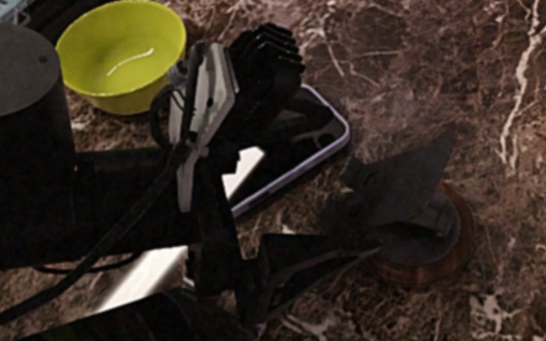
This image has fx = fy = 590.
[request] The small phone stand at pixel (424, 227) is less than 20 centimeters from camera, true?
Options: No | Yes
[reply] No
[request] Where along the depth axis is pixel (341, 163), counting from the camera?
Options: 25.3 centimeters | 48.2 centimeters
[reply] 48.2 centimeters
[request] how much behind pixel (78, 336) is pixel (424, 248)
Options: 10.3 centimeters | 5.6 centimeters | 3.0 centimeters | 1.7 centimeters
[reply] 10.3 centimeters
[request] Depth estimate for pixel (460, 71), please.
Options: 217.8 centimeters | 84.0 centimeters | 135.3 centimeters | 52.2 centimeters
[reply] 52.2 centimeters
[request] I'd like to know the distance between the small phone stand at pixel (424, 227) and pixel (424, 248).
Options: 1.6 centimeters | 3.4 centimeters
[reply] 1.6 centimeters
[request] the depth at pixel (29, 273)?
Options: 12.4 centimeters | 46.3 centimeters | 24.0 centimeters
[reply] 46.3 centimeters
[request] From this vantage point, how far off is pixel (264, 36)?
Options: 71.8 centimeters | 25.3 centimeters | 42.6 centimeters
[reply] 25.3 centimeters
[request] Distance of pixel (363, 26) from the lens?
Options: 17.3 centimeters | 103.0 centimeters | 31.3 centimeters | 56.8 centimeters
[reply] 56.8 centimeters
